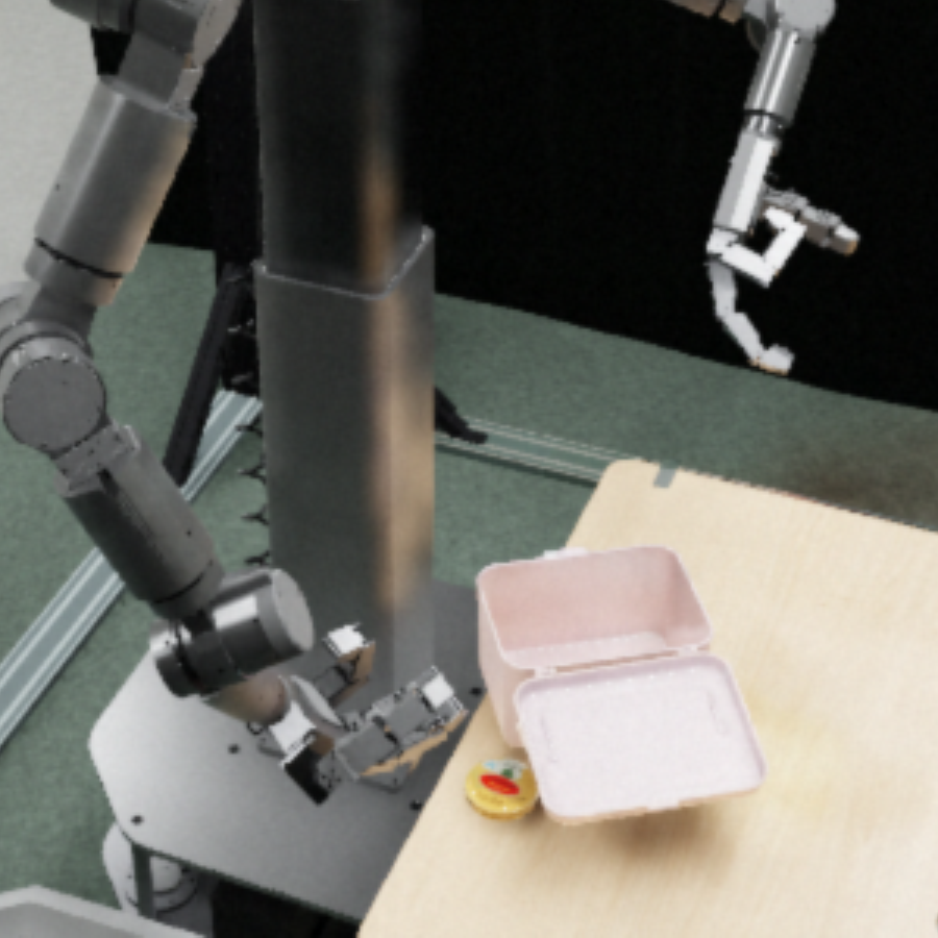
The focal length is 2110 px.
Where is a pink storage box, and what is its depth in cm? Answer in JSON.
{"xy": [586, 695], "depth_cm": 205.5}
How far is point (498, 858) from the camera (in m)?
2.02
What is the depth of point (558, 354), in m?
3.68
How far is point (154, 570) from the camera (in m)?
1.52
